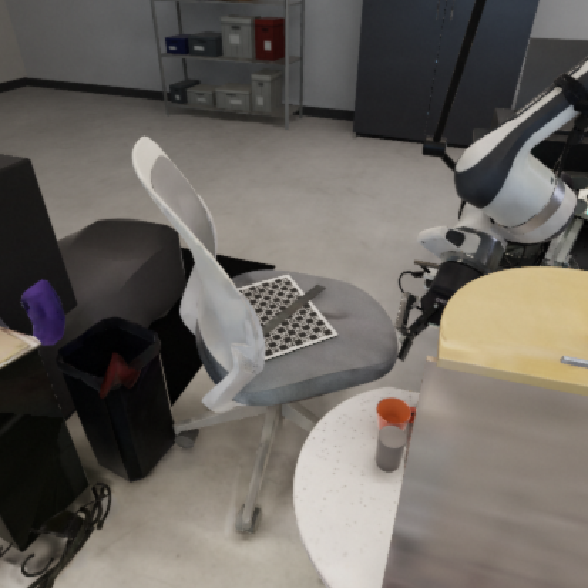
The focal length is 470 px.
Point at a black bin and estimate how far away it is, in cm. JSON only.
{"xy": [114, 429], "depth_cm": 119.1}
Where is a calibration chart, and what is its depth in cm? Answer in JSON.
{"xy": [294, 335], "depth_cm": 115.9}
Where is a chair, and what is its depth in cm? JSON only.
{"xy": [340, 358], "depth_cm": 111.4}
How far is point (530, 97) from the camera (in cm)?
162.3
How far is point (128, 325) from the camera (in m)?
1.26
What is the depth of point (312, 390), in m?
1.05
